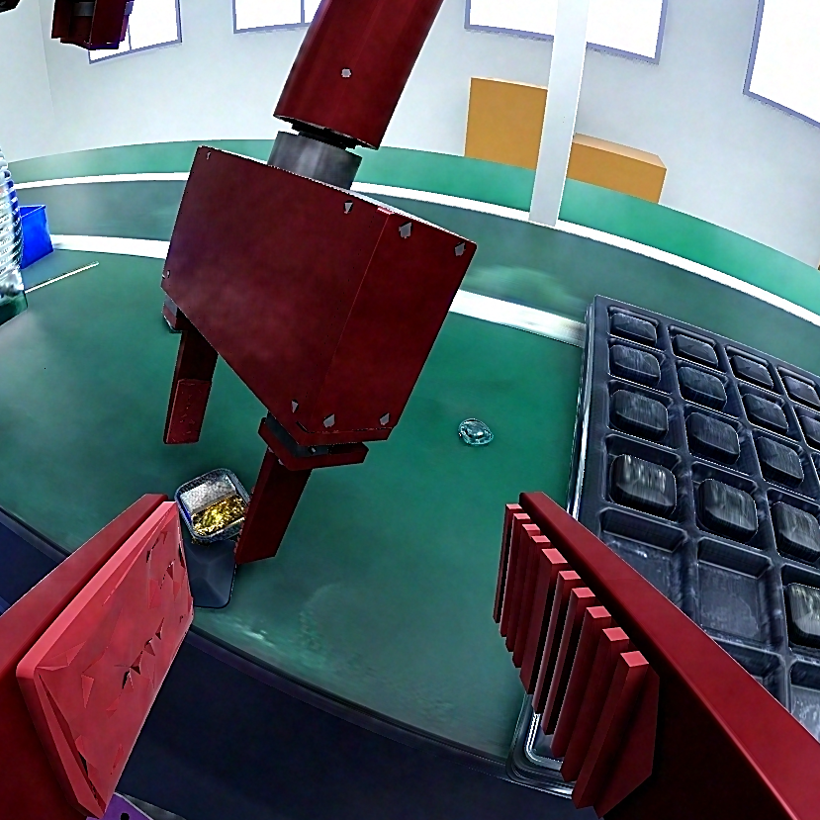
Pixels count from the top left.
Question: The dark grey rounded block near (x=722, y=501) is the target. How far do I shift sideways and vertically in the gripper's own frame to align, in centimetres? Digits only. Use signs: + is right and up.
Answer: (22.5, -5.6)

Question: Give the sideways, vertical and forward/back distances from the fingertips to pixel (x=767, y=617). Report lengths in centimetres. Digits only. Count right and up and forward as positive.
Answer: (22.6, -10.2, 10.5)

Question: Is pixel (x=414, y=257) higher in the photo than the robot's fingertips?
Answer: yes

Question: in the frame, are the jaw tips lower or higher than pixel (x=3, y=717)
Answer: higher

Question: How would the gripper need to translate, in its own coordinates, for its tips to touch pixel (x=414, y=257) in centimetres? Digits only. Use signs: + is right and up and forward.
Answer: (2.1, 5.7, 9.0)

